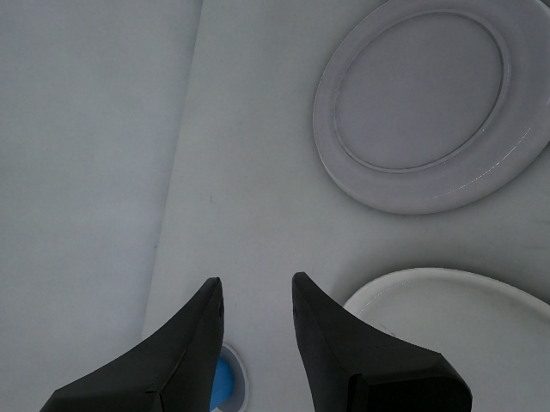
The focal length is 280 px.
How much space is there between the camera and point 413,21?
0.699ft

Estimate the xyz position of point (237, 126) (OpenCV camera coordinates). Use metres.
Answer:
(-0.049, -0.105, 0.366)

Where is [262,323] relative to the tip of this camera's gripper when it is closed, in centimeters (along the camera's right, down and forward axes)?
(-0.7, 9.8, 20.2)

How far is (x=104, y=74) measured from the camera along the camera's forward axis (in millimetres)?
362

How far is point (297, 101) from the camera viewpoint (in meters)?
0.31

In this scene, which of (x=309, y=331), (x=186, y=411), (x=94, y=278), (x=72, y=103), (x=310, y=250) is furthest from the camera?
(x=94, y=278)

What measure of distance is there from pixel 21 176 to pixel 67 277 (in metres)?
0.15

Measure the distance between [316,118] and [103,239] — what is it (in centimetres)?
35.6

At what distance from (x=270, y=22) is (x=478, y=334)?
37.5cm

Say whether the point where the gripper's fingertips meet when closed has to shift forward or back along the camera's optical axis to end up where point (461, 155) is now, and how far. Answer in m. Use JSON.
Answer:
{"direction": "forward", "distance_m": 0.069}

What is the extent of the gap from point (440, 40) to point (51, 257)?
487mm

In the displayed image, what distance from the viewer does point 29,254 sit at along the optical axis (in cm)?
35.1

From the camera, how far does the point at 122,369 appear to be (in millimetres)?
58

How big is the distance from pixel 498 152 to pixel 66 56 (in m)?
0.44

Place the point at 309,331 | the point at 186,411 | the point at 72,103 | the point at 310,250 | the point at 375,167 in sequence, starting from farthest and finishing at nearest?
1. the point at 72,103
2. the point at 310,250
3. the point at 375,167
4. the point at 309,331
5. the point at 186,411

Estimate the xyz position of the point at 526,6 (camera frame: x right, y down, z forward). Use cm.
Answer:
(15.6, -12.4, 17.2)

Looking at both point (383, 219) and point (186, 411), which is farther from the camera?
point (383, 219)

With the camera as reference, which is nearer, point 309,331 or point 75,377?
point 309,331

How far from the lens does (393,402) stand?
0.164 feet

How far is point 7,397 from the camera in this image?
14.69 inches

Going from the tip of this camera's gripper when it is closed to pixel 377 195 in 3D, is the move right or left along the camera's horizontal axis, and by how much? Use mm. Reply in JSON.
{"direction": "right", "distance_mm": 90}

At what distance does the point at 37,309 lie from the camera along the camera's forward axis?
37.3cm

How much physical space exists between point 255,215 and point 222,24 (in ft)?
0.93

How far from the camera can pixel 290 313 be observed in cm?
29.8

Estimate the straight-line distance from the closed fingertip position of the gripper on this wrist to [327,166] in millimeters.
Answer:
165

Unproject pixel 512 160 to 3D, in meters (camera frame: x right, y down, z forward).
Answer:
(0.150, -0.029, 0.176)

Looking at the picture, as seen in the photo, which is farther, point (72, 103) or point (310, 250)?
point (72, 103)
